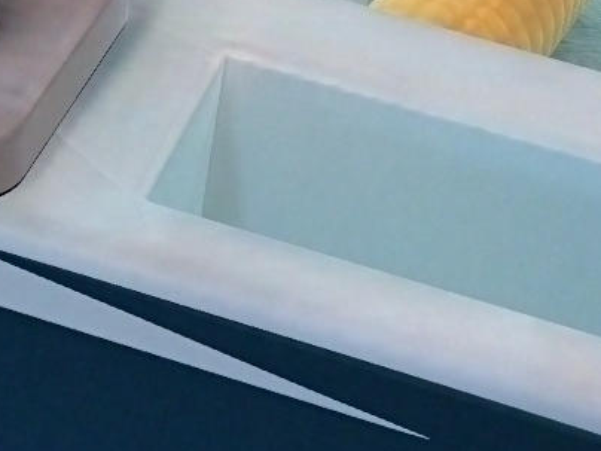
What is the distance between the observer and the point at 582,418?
0.138 meters

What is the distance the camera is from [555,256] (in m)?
0.182

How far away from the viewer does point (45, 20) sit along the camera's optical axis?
156 mm

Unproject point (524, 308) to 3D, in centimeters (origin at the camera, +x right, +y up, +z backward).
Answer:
(3.2, -1.2, -18.8)

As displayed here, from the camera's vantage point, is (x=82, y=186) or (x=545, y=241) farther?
(x=545, y=241)

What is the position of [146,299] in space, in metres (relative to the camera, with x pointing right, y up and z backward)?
(-0.017, -0.008, -0.140)

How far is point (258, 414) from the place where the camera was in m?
0.147

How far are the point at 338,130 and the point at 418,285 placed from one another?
3.7cm

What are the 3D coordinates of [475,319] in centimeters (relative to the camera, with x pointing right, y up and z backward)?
(1.9, -1.0, -14.4)

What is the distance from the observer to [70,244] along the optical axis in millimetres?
140

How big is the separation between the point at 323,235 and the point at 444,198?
0.019m

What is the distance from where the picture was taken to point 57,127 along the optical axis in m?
0.155

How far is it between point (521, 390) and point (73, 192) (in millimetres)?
54

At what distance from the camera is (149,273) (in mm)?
140

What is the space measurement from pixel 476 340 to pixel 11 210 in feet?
0.175

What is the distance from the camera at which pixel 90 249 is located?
14.0 cm

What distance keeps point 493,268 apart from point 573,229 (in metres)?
0.013

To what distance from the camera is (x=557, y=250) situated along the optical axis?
181mm

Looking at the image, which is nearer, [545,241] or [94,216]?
[94,216]
